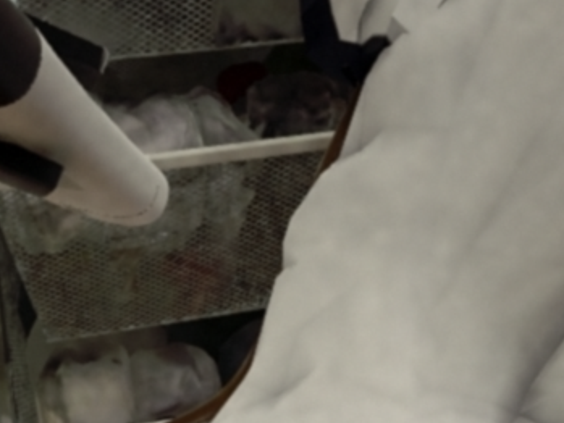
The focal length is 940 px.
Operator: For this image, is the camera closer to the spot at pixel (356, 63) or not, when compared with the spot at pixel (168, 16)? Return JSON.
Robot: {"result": true}
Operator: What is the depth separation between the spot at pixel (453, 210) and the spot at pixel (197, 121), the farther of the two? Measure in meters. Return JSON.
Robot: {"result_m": 0.179}
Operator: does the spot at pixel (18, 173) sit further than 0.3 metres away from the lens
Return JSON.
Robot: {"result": false}
